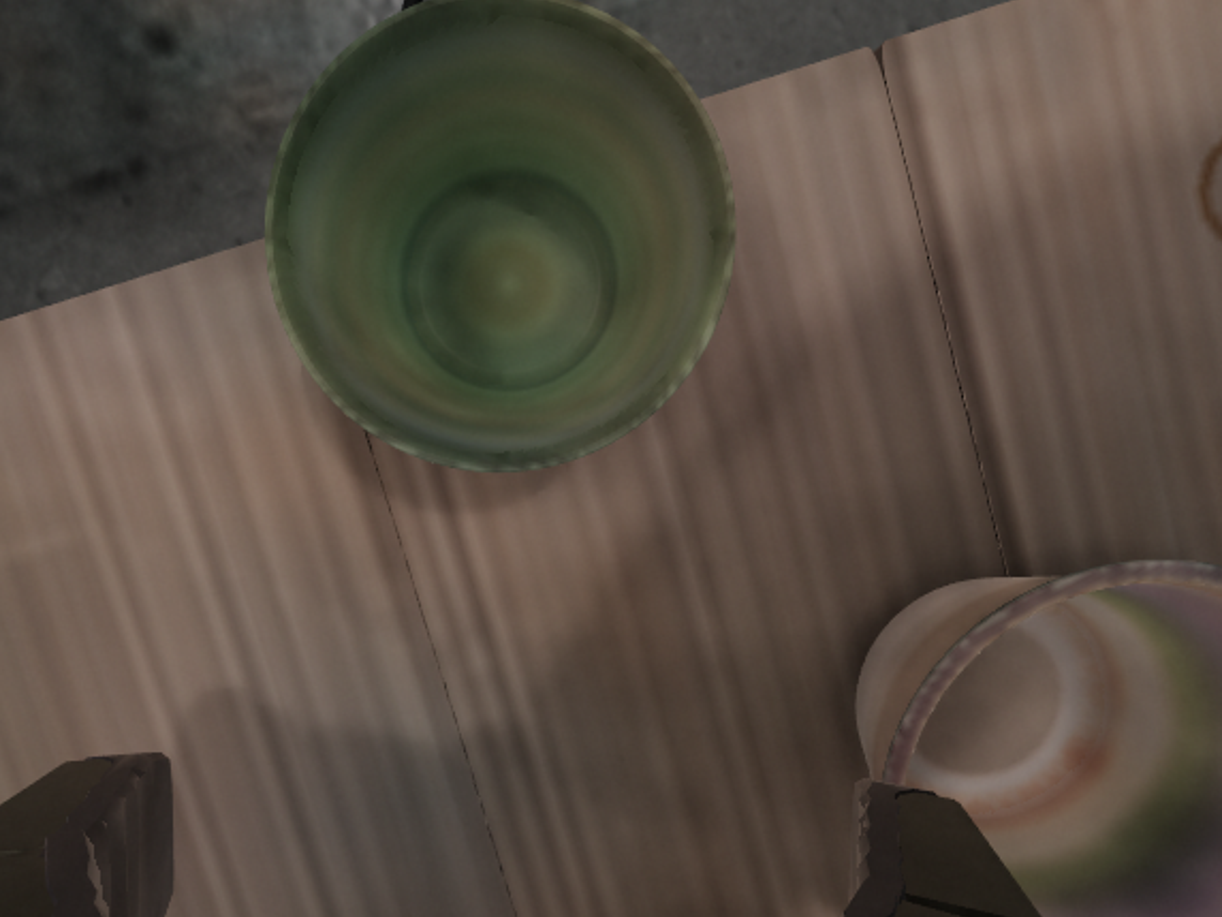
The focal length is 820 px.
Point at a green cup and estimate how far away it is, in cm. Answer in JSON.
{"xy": [468, 219], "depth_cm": 20.1}
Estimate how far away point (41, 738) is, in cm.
22.4
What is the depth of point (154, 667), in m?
0.22
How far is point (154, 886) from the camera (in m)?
0.12
